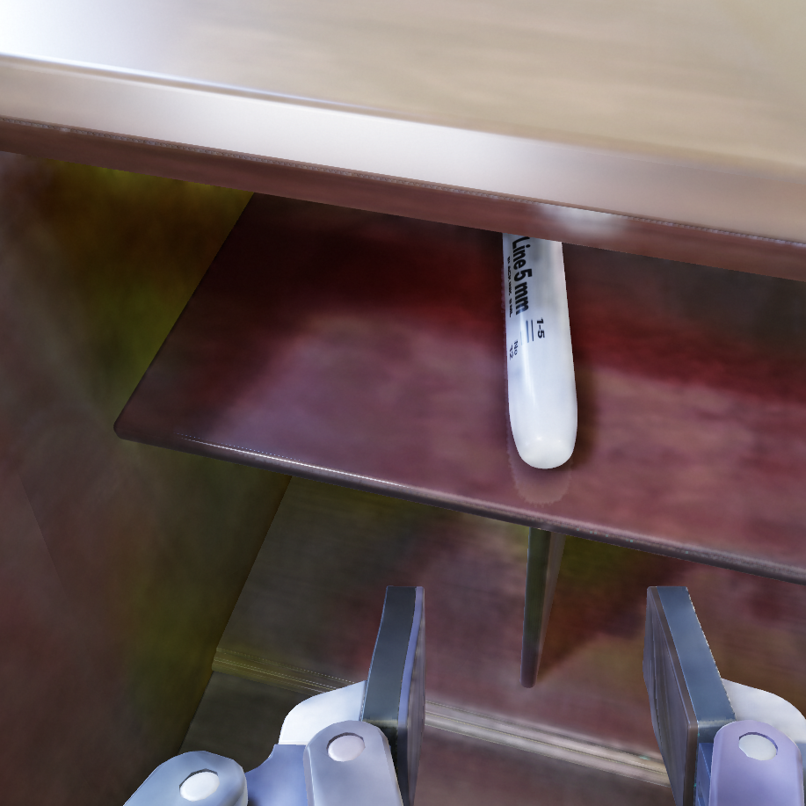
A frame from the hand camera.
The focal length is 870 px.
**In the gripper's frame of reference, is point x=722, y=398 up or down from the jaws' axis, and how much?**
13 millimeters up.

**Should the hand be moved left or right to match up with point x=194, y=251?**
Left.

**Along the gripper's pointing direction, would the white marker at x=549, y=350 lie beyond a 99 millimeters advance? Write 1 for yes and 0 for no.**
0

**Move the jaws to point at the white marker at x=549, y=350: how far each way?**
7 millimeters right / 29 millimeters up.

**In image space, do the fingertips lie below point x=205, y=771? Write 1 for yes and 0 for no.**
0.

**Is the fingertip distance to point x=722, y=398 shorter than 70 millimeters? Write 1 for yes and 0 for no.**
0

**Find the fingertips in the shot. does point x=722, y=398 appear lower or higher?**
Higher.

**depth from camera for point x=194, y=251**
263 millimeters.

